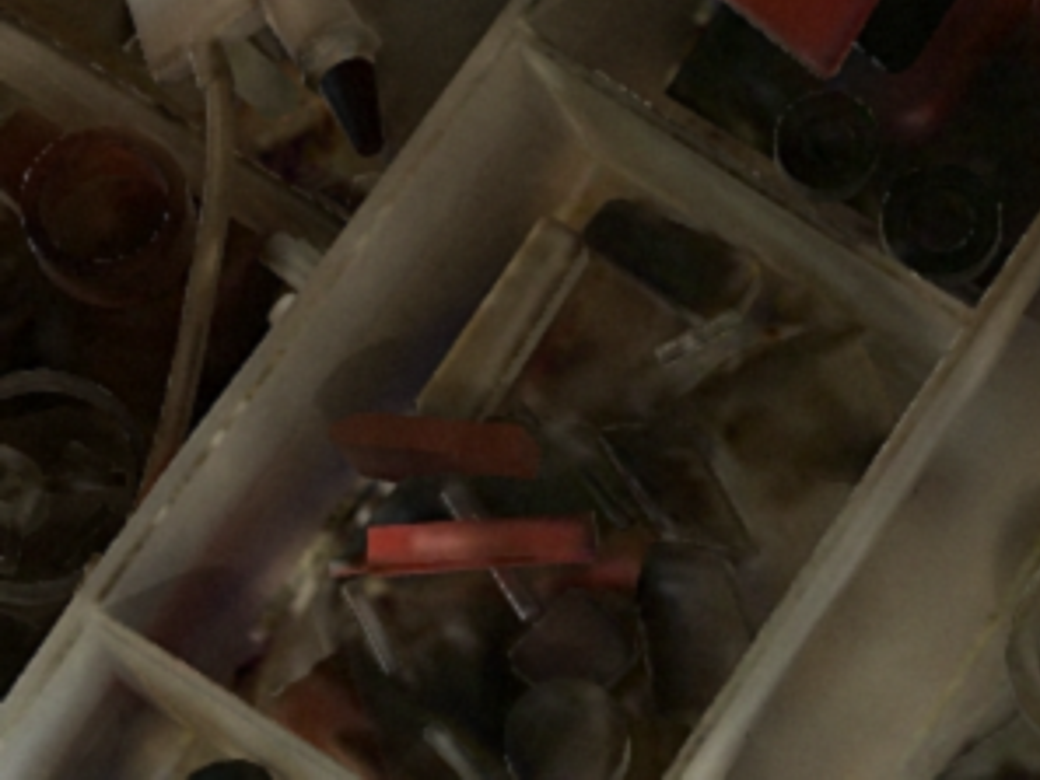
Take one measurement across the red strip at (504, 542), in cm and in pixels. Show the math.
Actual span ≈ 3.6 cm
Endpoints: (347, 553), (595, 536)
Span in pixels = √((595 − 347)² + (553 − 536)²) = 249 px
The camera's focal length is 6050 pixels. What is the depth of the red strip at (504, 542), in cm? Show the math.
Depth = focal length × actual span ÷ span in pixels = 6050 × 3.6 ÷ 249 = 87.5 cm
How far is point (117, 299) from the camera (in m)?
0.954
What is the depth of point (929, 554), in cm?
89.1
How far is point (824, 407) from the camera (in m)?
0.896
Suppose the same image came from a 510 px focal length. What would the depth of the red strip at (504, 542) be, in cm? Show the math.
Depth = focal length × actual span ÷ span in pixels = 510 × 3.6 ÷ 249 = 7.4 cm
